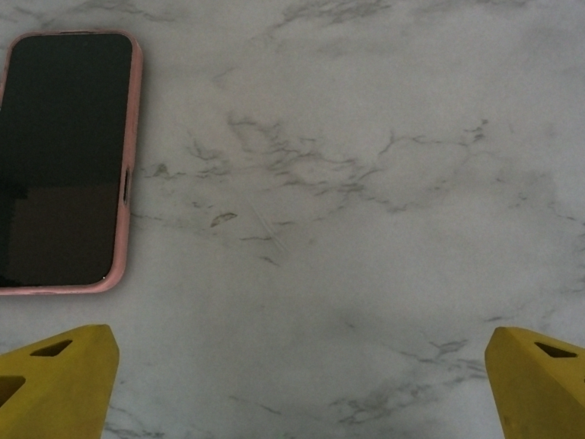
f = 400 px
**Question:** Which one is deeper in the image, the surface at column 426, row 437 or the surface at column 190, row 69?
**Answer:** surface at column 190, row 69

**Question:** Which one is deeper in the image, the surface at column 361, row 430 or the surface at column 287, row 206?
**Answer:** surface at column 287, row 206

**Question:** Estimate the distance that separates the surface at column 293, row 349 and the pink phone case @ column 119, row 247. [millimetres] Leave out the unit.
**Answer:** 100

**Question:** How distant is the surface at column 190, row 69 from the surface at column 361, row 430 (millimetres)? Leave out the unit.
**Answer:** 216

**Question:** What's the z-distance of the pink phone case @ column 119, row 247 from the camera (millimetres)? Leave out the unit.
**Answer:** 201

